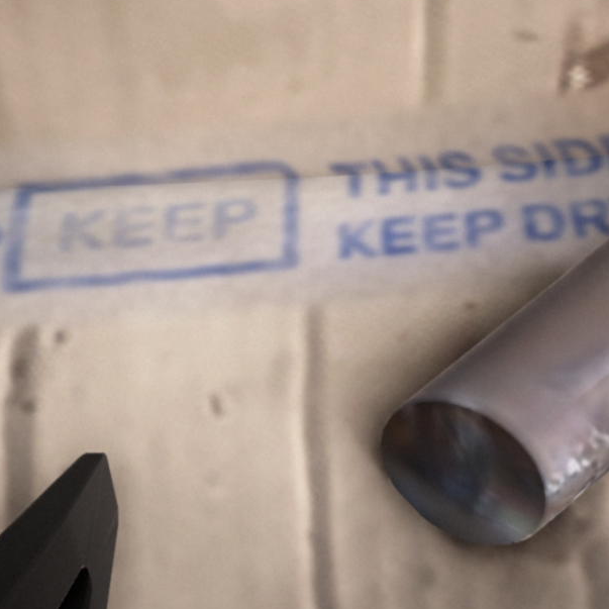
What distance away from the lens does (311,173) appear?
147 mm

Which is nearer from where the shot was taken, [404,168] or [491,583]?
[491,583]

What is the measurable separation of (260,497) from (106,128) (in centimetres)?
7.6

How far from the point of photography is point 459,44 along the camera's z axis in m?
0.14

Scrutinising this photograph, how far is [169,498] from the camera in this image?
0.13 meters

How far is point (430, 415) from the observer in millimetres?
116

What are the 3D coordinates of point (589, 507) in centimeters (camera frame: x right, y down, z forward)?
(4.9, 3.5, 12.8)

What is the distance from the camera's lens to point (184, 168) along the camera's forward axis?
147 millimetres

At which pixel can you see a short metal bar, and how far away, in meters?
(485, 473), 0.114 meters

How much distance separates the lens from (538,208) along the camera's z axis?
0.14 m

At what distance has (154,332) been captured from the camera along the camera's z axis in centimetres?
13.7

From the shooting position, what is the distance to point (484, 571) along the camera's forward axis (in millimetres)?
126

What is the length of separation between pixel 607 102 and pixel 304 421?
0.08 m

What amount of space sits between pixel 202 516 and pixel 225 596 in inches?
0.55

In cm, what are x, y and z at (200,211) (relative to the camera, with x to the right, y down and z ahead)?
(-2.0, -1.8, 14.5)

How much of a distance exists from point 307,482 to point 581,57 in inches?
3.72
